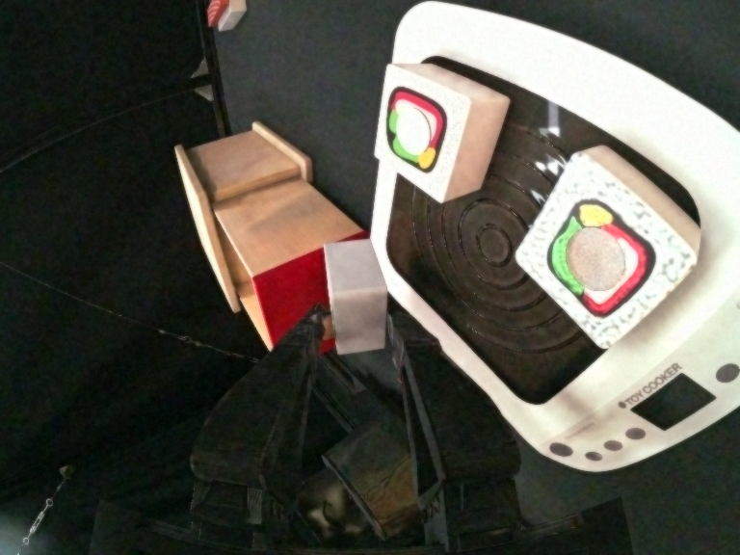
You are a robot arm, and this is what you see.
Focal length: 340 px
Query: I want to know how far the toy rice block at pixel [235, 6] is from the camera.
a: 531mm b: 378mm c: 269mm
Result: c: 269mm
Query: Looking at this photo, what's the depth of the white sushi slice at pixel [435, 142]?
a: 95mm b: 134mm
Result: a: 95mm
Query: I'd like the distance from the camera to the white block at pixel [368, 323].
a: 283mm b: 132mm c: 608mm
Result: b: 132mm
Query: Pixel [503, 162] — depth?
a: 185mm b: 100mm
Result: b: 100mm
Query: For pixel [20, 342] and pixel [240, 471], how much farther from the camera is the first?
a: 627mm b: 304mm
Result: b: 304mm
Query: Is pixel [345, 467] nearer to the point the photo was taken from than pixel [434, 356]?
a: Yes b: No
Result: b: No
